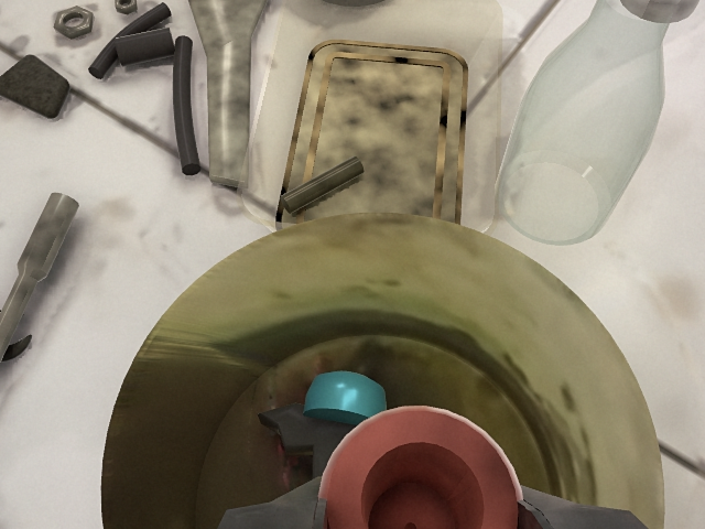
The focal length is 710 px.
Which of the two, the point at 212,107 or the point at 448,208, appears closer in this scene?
the point at 448,208

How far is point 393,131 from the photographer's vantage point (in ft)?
1.239

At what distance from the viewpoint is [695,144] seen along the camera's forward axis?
1.236ft

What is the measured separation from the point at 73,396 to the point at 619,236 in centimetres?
26.6

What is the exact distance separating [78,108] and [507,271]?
0.860 ft

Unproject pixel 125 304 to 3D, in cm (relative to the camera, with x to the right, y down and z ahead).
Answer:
(-10.6, 1.9, 33.0)

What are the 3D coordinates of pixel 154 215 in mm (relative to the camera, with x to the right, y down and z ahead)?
(-99, -25, 354)

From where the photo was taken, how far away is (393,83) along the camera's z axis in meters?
0.395

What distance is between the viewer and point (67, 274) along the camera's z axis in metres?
0.337

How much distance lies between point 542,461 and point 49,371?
0.216 m

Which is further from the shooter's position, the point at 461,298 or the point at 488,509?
the point at 461,298

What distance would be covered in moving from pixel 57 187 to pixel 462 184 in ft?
0.678

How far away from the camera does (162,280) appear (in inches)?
13.24

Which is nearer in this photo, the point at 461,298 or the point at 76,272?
the point at 461,298

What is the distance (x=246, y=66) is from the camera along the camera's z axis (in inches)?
15.47

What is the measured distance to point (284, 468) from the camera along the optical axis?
287 mm

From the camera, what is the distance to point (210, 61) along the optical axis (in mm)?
395
